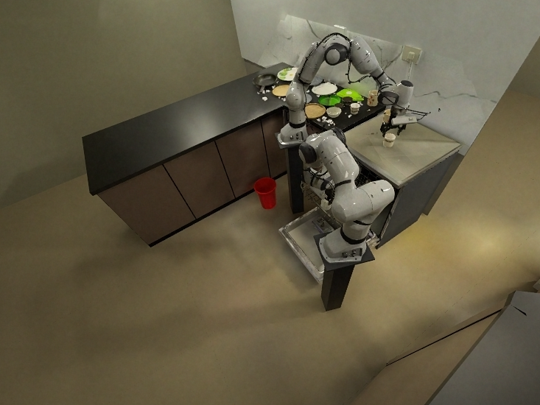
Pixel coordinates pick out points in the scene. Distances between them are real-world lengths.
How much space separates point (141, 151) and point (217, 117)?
68.5 centimetres

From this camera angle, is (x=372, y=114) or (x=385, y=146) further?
(x=372, y=114)

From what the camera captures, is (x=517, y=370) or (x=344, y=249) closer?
(x=517, y=370)

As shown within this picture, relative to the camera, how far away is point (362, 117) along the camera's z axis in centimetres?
186.9

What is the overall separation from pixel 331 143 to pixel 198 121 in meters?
1.539

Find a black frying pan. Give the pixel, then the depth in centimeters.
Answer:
(265, 79), 247.9 centimeters

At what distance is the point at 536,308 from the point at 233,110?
7.118ft

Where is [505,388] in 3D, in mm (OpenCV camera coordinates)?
(460, 364, 461)

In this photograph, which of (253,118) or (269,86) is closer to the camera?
(253,118)

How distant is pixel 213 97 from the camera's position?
93.82 inches

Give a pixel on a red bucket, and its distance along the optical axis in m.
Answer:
(268, 190), 2.516 m

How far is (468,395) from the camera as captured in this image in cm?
46.2

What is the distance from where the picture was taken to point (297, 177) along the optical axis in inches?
79.98

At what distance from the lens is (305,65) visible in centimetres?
136.8

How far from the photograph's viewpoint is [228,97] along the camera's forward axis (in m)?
2.346

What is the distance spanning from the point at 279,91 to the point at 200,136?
2.937 feet

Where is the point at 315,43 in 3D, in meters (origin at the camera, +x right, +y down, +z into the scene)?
(0.246, -0.849, 1.295)

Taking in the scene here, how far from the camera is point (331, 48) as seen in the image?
121.7 centimetres

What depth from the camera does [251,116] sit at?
2072 millimetres
